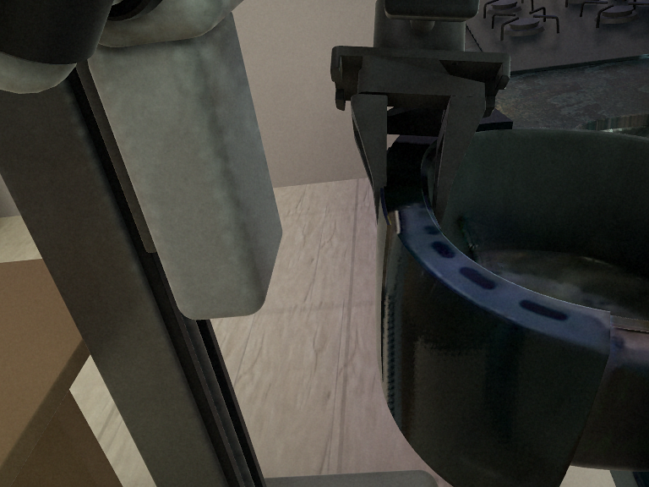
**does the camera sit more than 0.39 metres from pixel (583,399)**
No.

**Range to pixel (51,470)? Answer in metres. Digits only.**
0.952

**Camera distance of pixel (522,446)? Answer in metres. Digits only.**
0.258

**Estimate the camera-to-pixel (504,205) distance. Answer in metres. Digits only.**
0.449

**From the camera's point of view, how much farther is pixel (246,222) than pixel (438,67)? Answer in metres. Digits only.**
0.233

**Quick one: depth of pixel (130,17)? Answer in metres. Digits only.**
0.417

